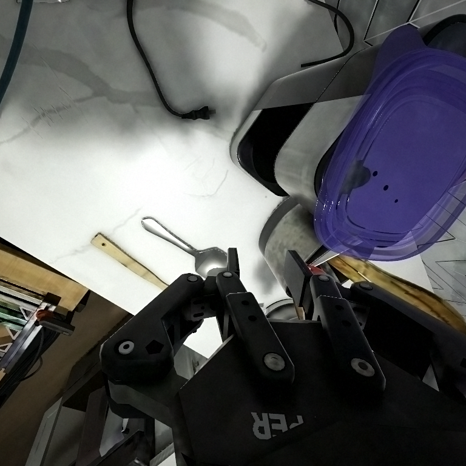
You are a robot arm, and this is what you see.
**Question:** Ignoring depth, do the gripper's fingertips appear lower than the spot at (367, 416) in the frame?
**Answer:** No.

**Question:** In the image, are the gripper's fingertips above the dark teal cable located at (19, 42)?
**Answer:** No.

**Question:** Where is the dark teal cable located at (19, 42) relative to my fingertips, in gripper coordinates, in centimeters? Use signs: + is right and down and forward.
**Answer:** -25.4, -18.6, 14.7

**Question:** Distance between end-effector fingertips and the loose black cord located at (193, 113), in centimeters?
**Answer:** 29.0

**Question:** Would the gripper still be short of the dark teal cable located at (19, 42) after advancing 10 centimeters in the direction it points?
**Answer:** Yes.

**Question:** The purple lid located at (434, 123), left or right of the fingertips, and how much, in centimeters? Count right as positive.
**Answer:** 14.6

